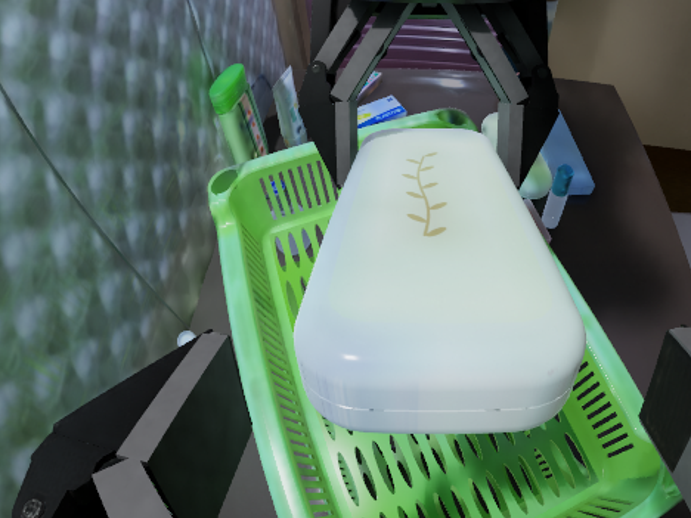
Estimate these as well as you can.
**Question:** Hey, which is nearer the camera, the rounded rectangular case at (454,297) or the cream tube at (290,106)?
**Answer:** rounded rectangular case

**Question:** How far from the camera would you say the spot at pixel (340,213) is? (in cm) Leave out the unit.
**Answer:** 13.1

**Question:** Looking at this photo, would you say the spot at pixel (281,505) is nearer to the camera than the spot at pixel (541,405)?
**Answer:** no

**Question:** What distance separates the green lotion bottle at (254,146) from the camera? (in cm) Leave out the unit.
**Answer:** 54.7

